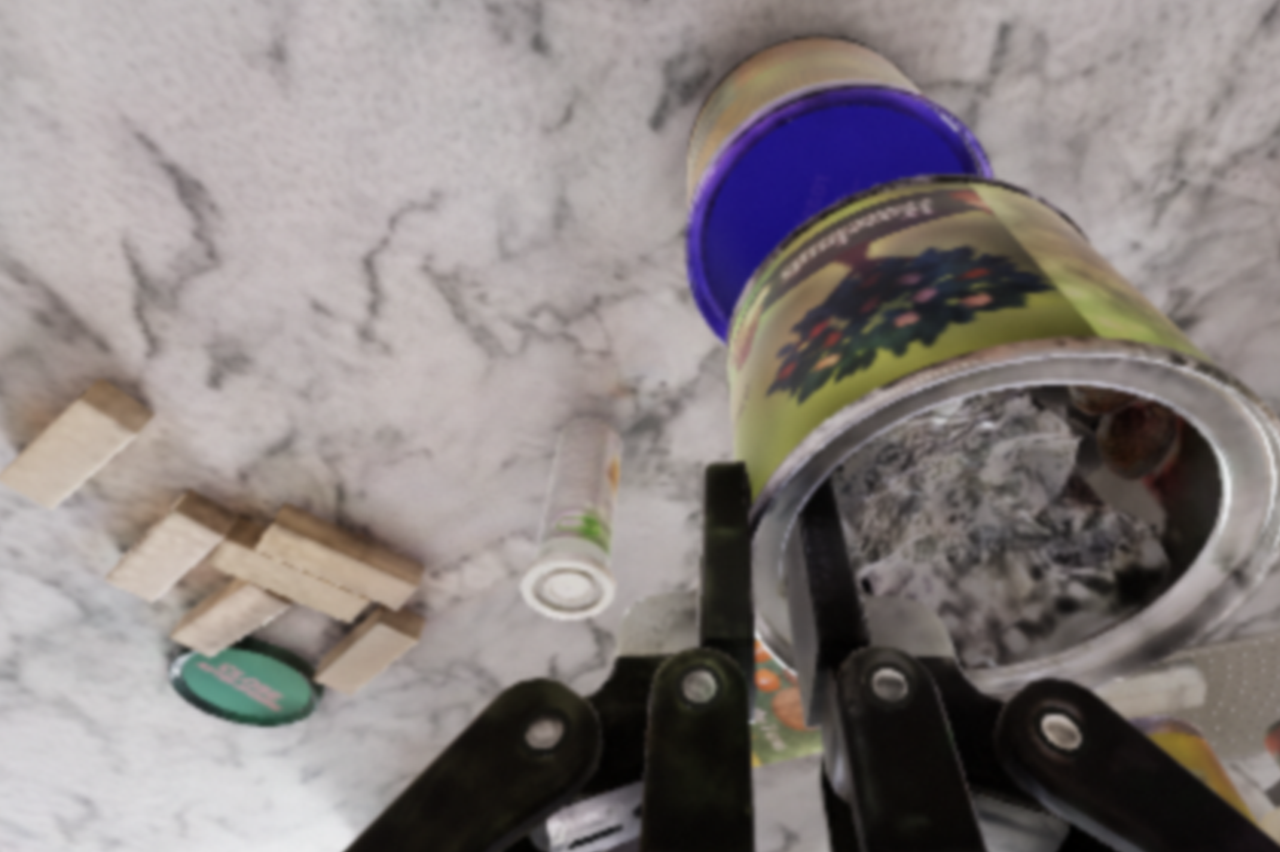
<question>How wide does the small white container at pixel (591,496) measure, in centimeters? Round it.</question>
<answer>Approximately 3 centimeters.</answer>
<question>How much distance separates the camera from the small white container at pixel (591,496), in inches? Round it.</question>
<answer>Estimated at 11 inches.</answer>
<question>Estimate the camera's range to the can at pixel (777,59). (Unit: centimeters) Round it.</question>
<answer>Depth: 22 centimeters.</answer>
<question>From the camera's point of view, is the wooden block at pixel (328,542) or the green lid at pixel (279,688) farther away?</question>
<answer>The green lid sits farther back.</answer>
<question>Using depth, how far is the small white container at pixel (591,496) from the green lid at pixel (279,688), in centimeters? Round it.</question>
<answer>Approximately 30 centimeters.</answer>
